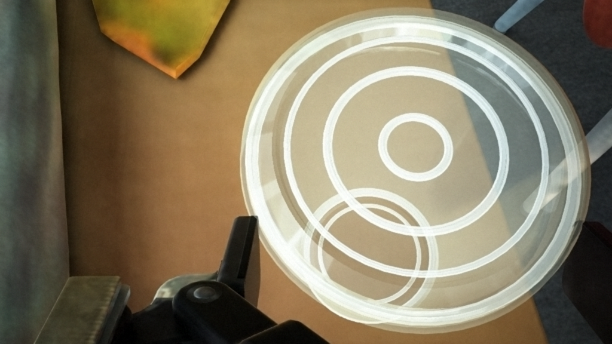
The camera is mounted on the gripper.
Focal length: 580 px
Input: Do you think pixel (82, 72) or pixel (5, 77) is closer to the camera?
Output: pixel (5, 77)
Input: Tell me: pixel (516, 12) or pixel (107, 193), which is nearer the camera?
Output: pixel (107, 193)
Input: i need the depth for pixel (184, 77)
[m]
Output: 0.311m
